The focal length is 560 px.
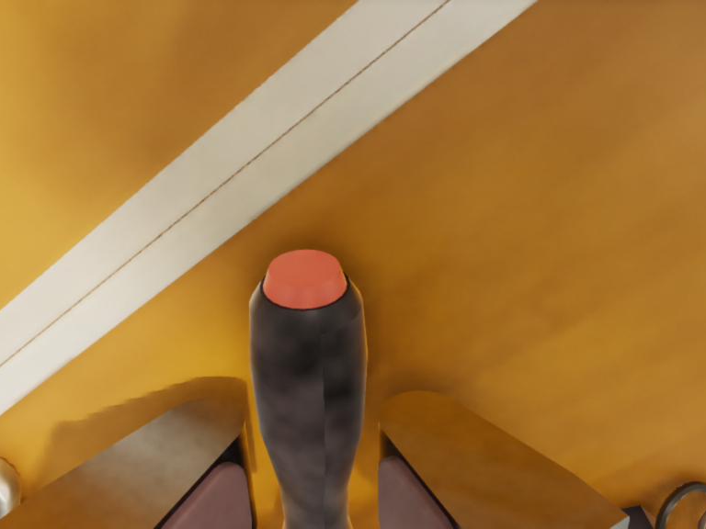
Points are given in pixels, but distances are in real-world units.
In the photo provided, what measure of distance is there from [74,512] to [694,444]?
0.175 m

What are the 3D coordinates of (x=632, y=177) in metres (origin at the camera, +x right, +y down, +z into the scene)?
(0.065, -0.020, 0.133)

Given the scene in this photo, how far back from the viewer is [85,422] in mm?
165

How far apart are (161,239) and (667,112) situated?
0.120 m

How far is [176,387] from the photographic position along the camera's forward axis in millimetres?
160

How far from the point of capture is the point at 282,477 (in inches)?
5.08

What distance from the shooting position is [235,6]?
11.2 centimetres

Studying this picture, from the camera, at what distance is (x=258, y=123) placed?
0.123 meters

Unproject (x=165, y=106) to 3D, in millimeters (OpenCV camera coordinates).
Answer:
(-41, -35, 121)

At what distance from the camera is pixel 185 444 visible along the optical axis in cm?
12.3

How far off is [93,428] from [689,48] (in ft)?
0.598

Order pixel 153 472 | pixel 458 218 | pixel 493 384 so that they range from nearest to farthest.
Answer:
pixel 153 472, pixel 458 218, pixel 493 384

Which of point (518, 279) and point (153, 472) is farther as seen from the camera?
point (518, 279)

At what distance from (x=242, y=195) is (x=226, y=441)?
0.056 m

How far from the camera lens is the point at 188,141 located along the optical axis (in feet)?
0.410

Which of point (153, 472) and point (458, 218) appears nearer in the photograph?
point (153, 472)

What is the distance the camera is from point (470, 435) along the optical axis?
12.5 cm

